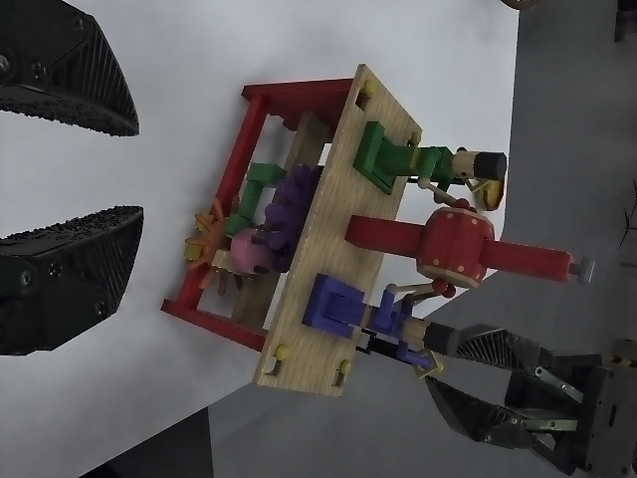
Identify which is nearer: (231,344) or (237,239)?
(237,239)

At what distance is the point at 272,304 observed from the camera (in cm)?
42.4

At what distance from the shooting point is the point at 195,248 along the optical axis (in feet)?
1.101

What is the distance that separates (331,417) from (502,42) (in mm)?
1533

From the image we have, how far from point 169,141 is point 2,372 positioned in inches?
6.43

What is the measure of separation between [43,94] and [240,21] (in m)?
0.257

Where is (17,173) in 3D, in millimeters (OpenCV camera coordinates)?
(-156, -34, 262)

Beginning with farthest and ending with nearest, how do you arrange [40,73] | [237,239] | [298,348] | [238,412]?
[238,412], [237,239], [298,348], [40,73]

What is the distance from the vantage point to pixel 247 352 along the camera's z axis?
1.344 ft

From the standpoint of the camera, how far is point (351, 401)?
1.982 metres

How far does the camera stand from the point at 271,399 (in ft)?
5.308

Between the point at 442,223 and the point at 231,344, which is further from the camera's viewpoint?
the point at 231,344

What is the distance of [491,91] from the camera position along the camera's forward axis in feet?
2.276

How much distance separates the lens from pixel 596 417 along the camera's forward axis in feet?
1.216

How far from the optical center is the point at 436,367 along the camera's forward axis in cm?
30.5

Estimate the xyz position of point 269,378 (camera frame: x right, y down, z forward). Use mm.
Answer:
(-26, 75, 270)

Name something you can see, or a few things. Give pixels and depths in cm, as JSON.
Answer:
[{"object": "green blocky shaft", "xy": [250, 203], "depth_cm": 32.0}, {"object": "orange spoked toy", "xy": [218, 237], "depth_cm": 32.3}, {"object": "deck", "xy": [340, 234], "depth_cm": 30.0}, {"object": "green drummer", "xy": [439, 167], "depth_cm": 28.0}, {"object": "blue drummer", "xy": [404, 323], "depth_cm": 26.4}, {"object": "pink toy block", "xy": [246, 257], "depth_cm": 30.3}]

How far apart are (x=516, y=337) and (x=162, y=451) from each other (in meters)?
0.779
